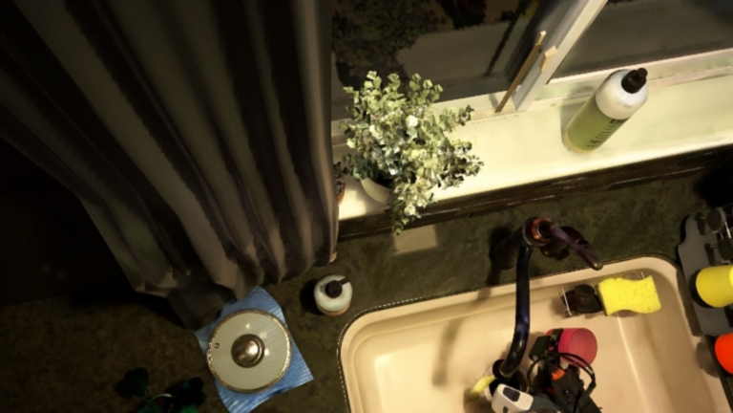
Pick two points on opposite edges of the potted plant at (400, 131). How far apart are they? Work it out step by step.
True size ≈ 18.0 cm
Edges: (364, 82), (444, 190)
Apparent size = √((444 - 364)² + (190 - 82)²) = 134 px
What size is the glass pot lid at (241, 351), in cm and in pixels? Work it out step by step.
True size ≈ 15.6 cm
Edges: (206, 351), (291, 351)
Apparent size = 291 - 206 = 85 px
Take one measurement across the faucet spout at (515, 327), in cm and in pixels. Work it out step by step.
True size ≈ 19.6 cm
Edges: (504, 381), (529, 267)
Apparent size = √((529 - 504)² + (381 - 267)²) = 117 px
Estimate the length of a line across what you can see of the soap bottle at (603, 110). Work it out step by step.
True size ≈ 6.0 cm
Edges: (590, 97), (619, 127)
Apparent size = √((619 - 590)² + (127 - 97)²) = 42 px
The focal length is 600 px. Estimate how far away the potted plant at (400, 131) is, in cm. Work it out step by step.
Depth = focal length · true size / apparent size = 600 · 18.0 / 134 = 80.6 cm
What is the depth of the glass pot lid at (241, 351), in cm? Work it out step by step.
Depth = focal length · true size / apparent size = 600 · 15.6 / 85 = 110.1 cm
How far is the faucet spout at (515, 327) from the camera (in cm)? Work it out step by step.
Depth = focal length · true size / apparent size = 600 · 19.6 / 117 = 100.5 cm
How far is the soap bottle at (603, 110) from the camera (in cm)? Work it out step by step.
Depth = focal length · true size / apparent size = 600 · 6.0 / 42 = 85.7 cm
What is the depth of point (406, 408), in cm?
132.7
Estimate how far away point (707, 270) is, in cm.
114.0
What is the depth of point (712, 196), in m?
1.277
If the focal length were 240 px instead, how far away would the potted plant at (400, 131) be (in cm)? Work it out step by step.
Depth = focal length · true size / apparent size = 240 · 18.0 / 134 = 32.2 cm
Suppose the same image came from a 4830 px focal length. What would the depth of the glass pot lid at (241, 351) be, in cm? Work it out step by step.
Depth = focal length · true size / apparent size = 4830 · 15.6 / 85 = 886.4 cm
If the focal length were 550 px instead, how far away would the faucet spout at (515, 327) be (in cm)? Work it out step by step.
Depth = focal length · true size / apparent size = 550 · 19.6 / 117 = 92.1 cm
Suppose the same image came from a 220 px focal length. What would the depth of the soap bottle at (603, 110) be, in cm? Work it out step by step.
Depth = focal length · true size / apparent size = 220 · 6.0 / 42 = 31.4 cm
